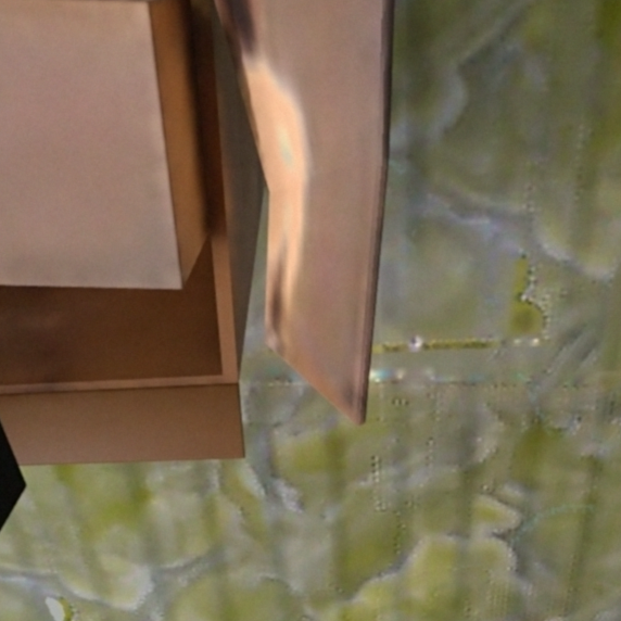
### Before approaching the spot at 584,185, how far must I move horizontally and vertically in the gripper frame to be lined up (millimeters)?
right by 105 millimetres, down by 55 millimetres

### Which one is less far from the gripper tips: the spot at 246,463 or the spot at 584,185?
the spot at 584,185

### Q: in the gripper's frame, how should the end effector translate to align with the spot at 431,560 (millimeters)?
right by 42 millimetres, down by 311 millimetres

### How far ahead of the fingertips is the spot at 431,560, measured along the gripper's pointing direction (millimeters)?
175 millimetres

